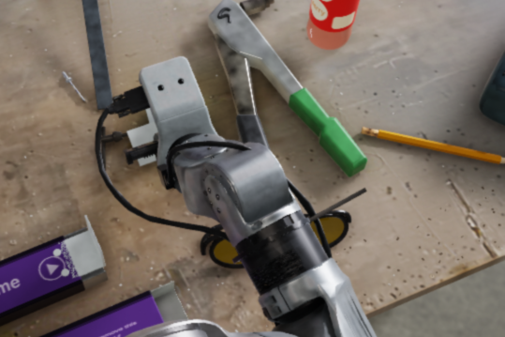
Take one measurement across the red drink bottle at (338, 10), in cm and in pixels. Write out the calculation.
Actual size ≈ 5.1 cm
Edges: (310, 5), (355, 13)
Apparent size = √((355 - 310)² + (13 - 5)²) = 46 px
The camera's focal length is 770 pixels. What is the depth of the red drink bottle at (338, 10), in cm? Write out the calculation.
Distance from the camera = focal length × actual size / apparent size = 770 × 5.1 / 46 = 85.4 cm
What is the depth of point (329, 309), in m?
0.54
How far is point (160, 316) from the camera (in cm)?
71.9
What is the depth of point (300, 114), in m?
0.85
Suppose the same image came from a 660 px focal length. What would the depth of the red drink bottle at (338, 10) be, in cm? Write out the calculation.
Distance from the camera = focal length × actual size / apparent size = 660 × 5.1 / 46 = 73.2 cm
